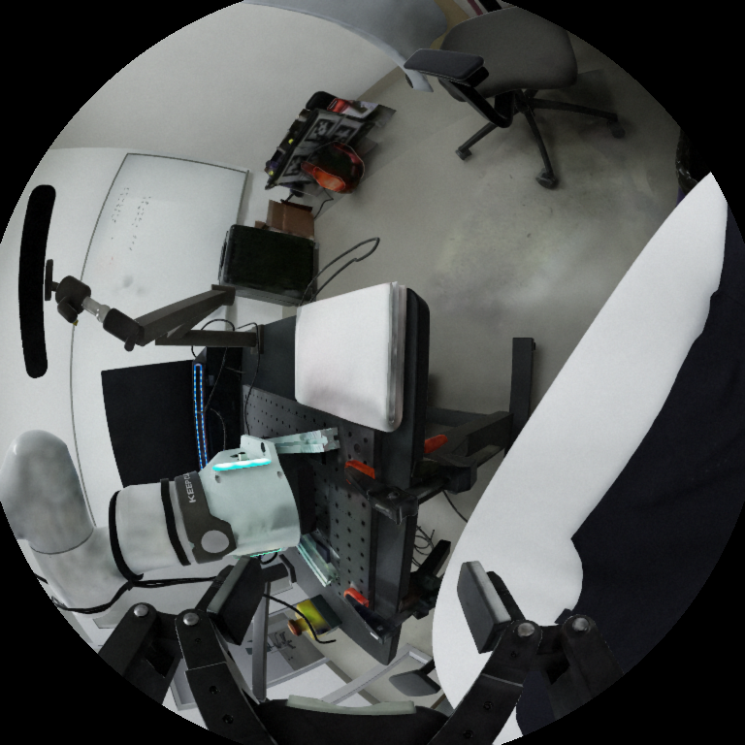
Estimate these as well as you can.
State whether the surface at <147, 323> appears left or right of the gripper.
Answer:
left
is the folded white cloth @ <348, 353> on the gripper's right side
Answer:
No
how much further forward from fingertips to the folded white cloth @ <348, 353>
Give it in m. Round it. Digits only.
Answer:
0.16
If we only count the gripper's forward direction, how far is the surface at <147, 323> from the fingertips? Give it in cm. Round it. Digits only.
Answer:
9
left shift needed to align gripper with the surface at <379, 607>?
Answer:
No
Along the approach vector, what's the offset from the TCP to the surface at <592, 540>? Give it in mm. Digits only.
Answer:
15
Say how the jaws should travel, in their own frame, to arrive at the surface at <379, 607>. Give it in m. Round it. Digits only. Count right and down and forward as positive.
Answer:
(0.02, 0.25, 0.16)
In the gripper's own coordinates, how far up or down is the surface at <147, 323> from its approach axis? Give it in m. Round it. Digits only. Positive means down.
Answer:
-0.13
